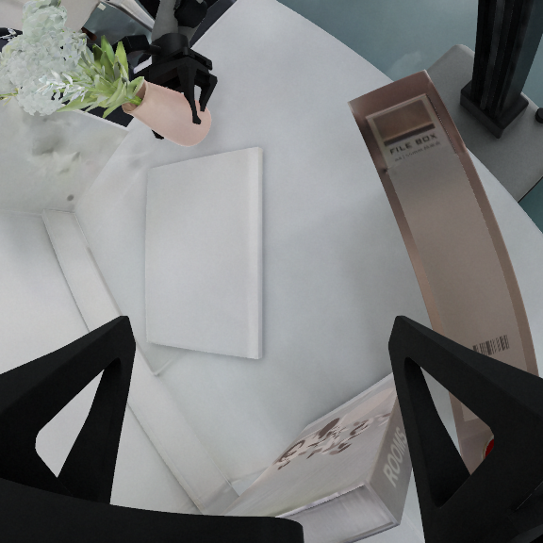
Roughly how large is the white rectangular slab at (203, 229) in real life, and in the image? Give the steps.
True span ~ 29.8 cm
Opposite edges: (203, 351), (204, 156)
Span in the image = sqrt((204 - 203)**2 + (351 - 156)**2) = 195 px
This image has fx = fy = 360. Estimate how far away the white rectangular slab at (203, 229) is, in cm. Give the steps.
Distance = focal length * true span / span in the image = 360 * 29.8 / 195 = 55.0 cm
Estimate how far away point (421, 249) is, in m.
0.191
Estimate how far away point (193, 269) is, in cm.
53.4
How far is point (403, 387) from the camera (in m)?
0.105
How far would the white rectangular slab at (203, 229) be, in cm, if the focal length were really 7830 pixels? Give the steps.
Distance = focal length * true span / span in the image = 7830 * 29.8 / 195 = 1196.6 cm
